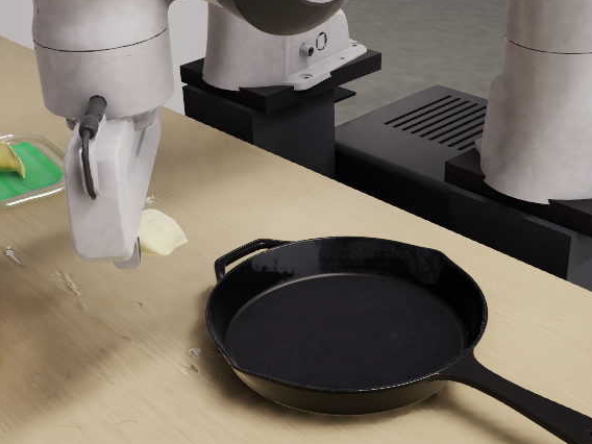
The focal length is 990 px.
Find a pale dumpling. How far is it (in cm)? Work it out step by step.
Location: (152, 235)
Edges: (159, 256), (165, 214)
Apparent size = sqrt((165 - 159)**2 + (256 - 214)**2) = 42 px
Actual size ~ 3.1 cm
Depth = focal length * actual size / apparent size = 990 * 3.1 / 42 = 73.1 cm
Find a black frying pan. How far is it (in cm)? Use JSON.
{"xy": [369, 333], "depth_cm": 78.1}
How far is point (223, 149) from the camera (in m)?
1.116
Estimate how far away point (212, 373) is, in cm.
75.7
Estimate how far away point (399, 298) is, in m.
0.820
